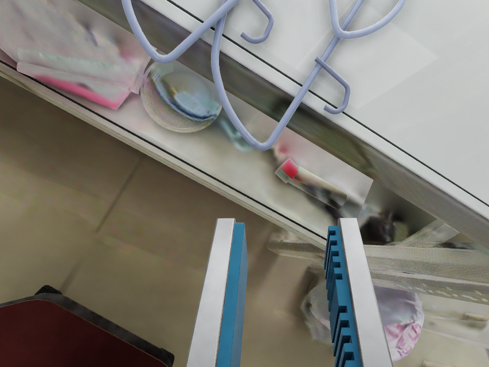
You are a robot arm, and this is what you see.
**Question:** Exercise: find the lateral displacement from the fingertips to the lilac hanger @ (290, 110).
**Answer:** right: 0.4 cm

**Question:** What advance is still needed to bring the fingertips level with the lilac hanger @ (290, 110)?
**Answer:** roughly 13.1 cm

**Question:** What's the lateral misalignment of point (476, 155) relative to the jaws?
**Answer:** right: 15.0 cm

